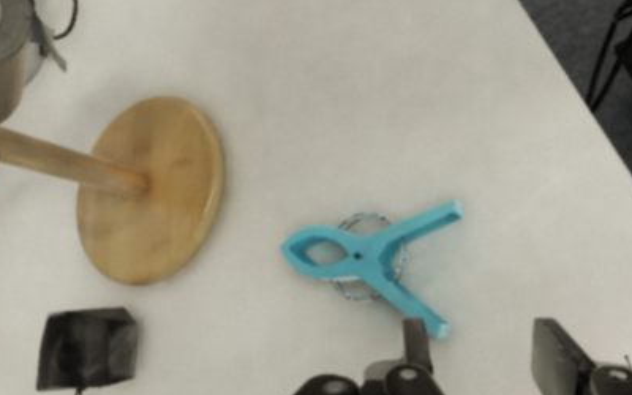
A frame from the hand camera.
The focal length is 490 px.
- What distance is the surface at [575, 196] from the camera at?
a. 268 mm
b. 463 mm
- a
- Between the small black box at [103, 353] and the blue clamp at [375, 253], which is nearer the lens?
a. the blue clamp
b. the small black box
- a
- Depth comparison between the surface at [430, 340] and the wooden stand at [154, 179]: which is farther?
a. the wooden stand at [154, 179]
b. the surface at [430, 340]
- a
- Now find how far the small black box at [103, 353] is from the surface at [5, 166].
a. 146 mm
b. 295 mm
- b
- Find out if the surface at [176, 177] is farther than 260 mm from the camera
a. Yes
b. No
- a
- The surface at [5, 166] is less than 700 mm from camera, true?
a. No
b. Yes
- b
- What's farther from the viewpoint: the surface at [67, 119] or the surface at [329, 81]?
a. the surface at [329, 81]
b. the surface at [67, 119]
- b
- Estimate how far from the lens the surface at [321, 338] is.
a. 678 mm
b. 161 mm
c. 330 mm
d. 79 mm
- c
